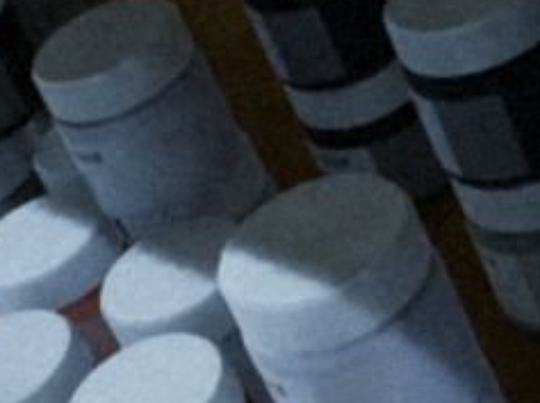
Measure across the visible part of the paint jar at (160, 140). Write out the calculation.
Physical size ≈ 4.7 cm
Endpoints: (85, 179), (227, 106)
Size in the image = √((227 − 85)² + (179 − 106)²) = 160 px
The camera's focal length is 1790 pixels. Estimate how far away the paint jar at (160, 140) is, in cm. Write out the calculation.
Distance from the camera = focal length × physical size ÷ size in the image = 1790 × 4.7 ÷ 160 = 52.6 cm
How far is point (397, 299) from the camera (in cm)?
38.1
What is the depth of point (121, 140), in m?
0.509
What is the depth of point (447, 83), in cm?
45.5
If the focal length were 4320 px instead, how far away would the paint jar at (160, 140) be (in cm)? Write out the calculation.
Distance from the camera = focal length × physical size ÷ size in the image = 4320 × 4.7 ÷ 160 = 126.9 cm
